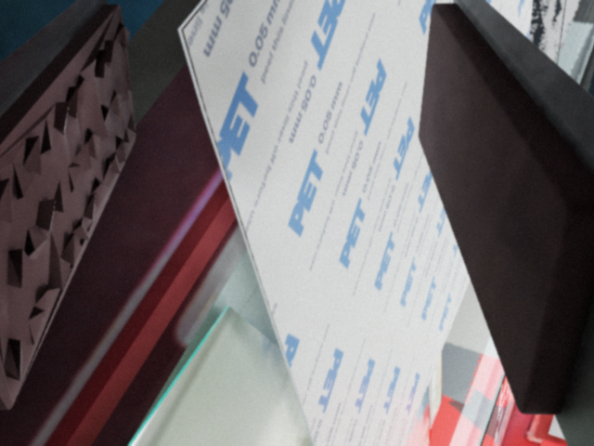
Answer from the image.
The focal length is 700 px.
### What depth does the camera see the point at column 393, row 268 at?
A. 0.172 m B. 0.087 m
A

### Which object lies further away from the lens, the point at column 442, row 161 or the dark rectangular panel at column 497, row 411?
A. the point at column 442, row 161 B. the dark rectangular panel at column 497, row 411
B

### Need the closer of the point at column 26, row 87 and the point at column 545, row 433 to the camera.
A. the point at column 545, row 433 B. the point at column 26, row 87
B

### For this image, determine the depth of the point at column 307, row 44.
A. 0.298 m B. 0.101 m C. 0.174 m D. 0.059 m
B

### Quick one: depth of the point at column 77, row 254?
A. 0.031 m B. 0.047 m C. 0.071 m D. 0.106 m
C

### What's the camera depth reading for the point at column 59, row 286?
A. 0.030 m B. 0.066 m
B

